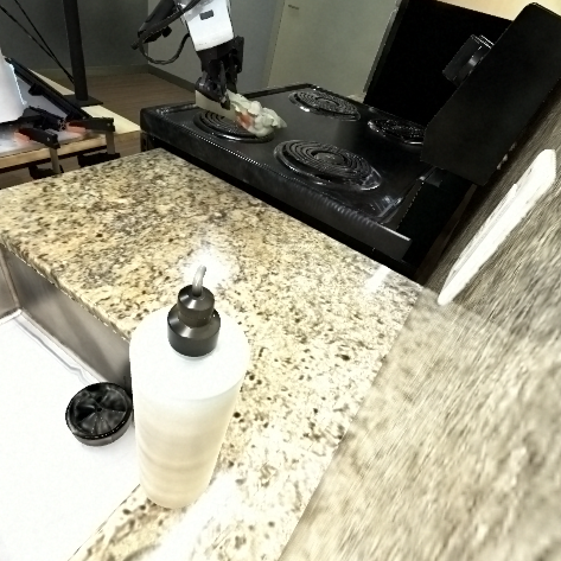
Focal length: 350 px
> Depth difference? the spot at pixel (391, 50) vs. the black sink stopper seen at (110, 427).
The spot at pixel (391, 50) is 88.3 centimeters farther back.
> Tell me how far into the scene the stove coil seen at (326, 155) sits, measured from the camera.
Around 77.3 centimeters.
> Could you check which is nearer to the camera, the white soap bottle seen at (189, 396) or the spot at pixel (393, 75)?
The white soap bottle seen at (189, 396) is nearer.
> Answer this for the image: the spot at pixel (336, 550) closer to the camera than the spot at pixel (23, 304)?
Yep
